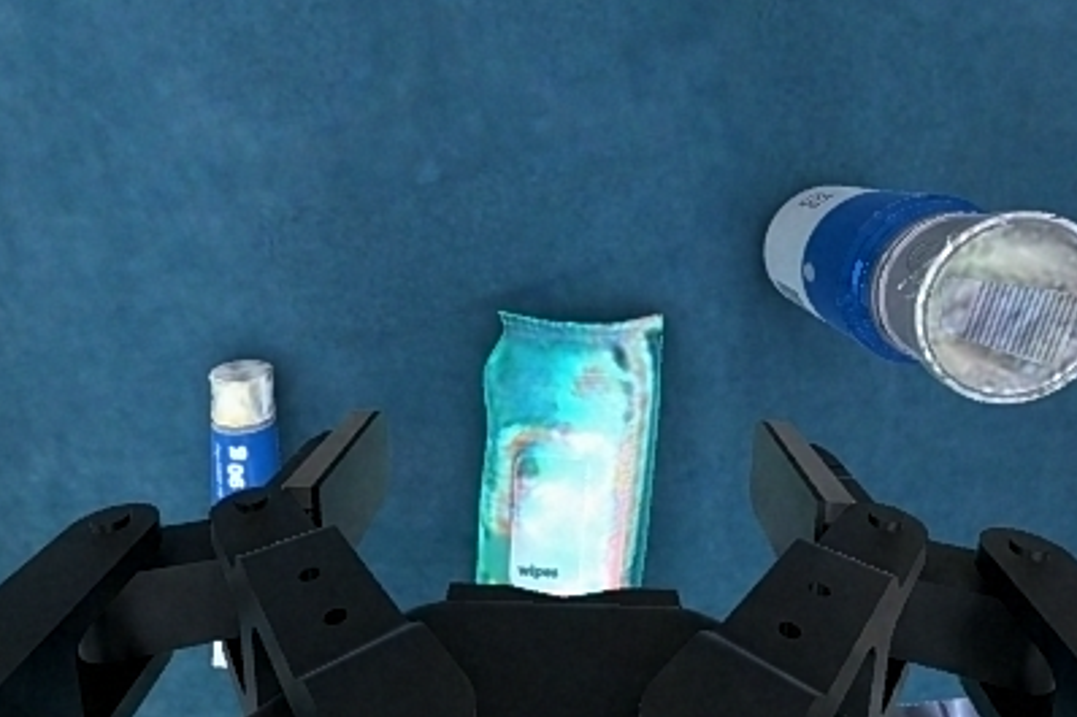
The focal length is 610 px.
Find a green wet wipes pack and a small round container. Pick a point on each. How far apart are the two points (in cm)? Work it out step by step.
Green wet wipes pack: pixel (607, 396), depth ≈ 31.1 cm
Small round container: pixel (902, 280), depth ≈ 20.1 cm
Gap in the image plane ≈ 10.7 cm
Depth gap = 31.1 - 20.1 = 11.0 cm
Distance = sqrt(gap in the image plane^2 + depth gap^2) = sqrt(10.7^2 + 11.0^2) = 15.3 cm
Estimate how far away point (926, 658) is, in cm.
9.3
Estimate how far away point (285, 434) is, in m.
0.36
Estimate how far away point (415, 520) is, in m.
0.37
